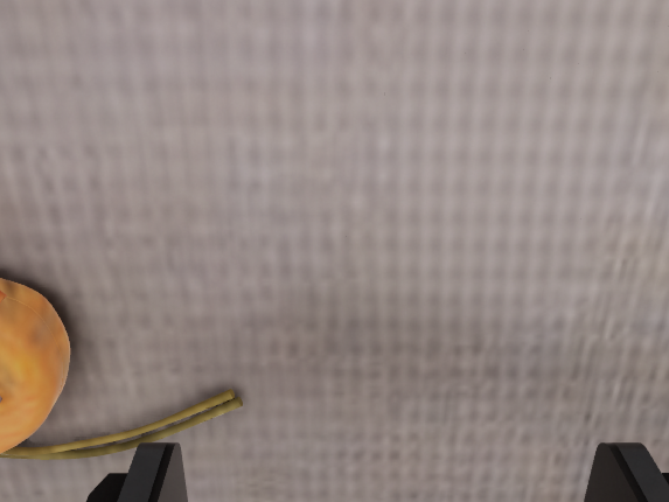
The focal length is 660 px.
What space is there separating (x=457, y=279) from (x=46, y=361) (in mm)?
151

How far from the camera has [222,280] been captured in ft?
0.814

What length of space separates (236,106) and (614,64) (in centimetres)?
12.3

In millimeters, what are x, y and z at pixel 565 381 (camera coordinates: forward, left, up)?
(270, -94, -53)

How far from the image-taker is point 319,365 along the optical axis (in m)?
0.266

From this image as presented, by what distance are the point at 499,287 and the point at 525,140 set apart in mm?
57

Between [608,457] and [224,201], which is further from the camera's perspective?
[224,201]

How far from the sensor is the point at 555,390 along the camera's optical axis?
10.72 inches

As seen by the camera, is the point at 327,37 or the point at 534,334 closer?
the point at 327,37

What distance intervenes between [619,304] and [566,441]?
0.228 feet

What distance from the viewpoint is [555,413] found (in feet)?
0.911

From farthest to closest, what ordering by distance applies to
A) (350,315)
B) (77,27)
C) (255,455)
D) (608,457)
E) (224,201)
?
(255,455) > (350,315) > (224,201) > (77,27) > (608,457)

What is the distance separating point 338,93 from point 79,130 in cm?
8.8

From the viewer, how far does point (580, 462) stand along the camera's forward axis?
29.0cm

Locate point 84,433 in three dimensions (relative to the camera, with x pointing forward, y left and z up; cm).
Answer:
(28.1, 10.6, -7.8)

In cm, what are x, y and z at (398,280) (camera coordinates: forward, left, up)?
(24.9, -2.4, -1.1)

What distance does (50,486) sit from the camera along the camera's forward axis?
0.965 ft

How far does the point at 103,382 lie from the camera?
0.882ft

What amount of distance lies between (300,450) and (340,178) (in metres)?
0.125

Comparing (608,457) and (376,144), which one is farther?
(376,144)

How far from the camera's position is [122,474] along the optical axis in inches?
4.65

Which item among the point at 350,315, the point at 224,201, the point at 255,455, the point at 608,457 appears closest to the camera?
the point at 608,457

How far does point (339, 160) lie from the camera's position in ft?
0.747
